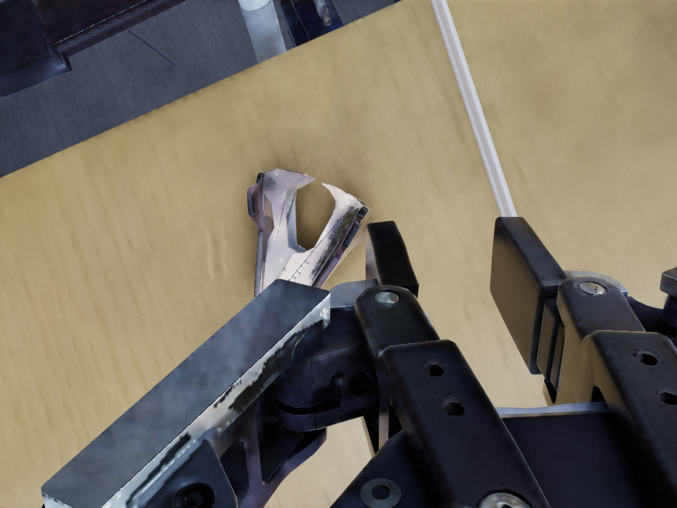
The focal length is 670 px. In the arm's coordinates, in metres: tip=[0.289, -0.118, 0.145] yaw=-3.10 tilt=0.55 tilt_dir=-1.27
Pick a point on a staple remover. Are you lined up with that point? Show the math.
Staple remover: at (273, 198)
Going straight down, the gripper lands at: (437, 274)
Gap right in the picture ≈ -0.059 m
Gap up in the picture ≈ 0.029 m
Picture right, in the arm's axes = (cos(yaw), sin(yaw)) = (cos(-3.10), sin(-3.10)) = (-0.999, -0.042)
Picture up, in the arm's axes = (-sin(yaw), cos(yaw)) = (0.042, -0.999)
Move = gap right * picture right + gap up * picture up = -0.059 * (-0.999, -0.042) + 0.029 * (0.042, -0.999) = (0.060, -0.026) m
New position = tip + move = (0.289, -0.118) + (0.060, -0.026) = (0.349, -0.144) m
Distance to move = sqrt(0.060^2 + (-0.026)^2) = 0.065 m
Lined up (within 0.02 m)? 0.065 >= 0.02, so no
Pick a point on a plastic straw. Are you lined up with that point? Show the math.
Plastic straw: at (488, 155)
Going straight down, the gripper lands at: (437, 274)
Gap right in the picture ≈ 0.022 m
Gap up in the picture ≈ 0.045 m
Picture right, in the arm's axes = (cos(yaw), sin(yaw)) = (cos(-3.10), sin(-3.10)) = (-0.999, -0.042)
Picture up, in the arm's axes = (-sin(yaw), cos(yaw)) = (0.042, -0.999)
Move = gap right * picture right + gap up * picture up = 0.022 * (-0.999, -0.042) + 0.045 * (0.042, -0.999) = (-0.020, -0.046) m
New position = tip + move = (0.289, -0.118) + (-0.020, -0.046) = (0.269, -0.164) m
Distance to move = sqrt((-0.020)^2 + (-0.046)^2) = 0.050 m
Lined up (within 0.02 m)? 0.050 >= 0.02, so no
